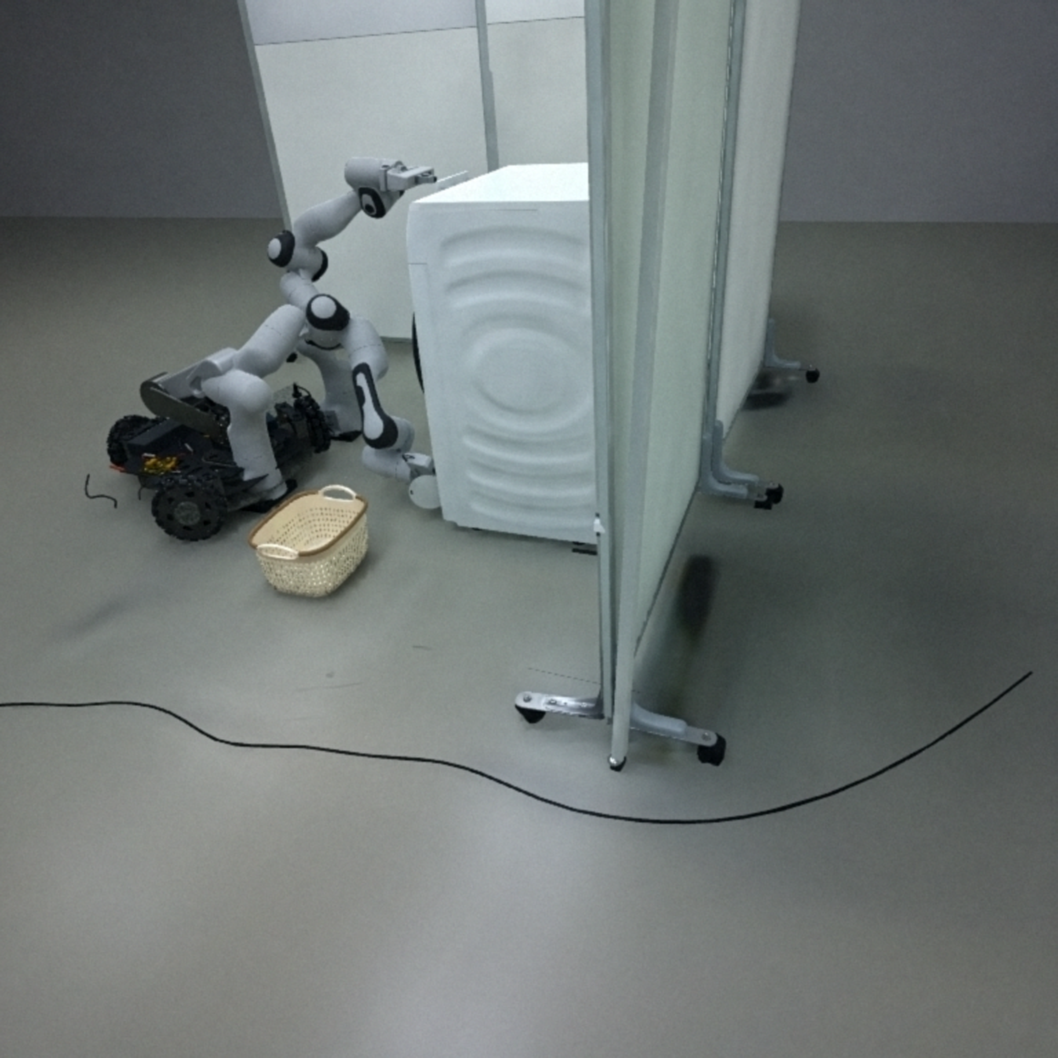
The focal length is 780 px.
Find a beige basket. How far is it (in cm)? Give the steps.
Position in the image: (294, 571)
Edge pixels: (270, 583), (359, 494)
Size in pixels = sqrt((359 - 270)^2 + (583 - 494)^2) = 126 px
Real size ≈ 32.4 cm
Distance = focal length * real size / size in pixels = 780 * 32.4 / 126 = 200.6 cm
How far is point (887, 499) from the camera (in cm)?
217.8
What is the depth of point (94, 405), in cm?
315.7
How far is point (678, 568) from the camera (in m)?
1.96
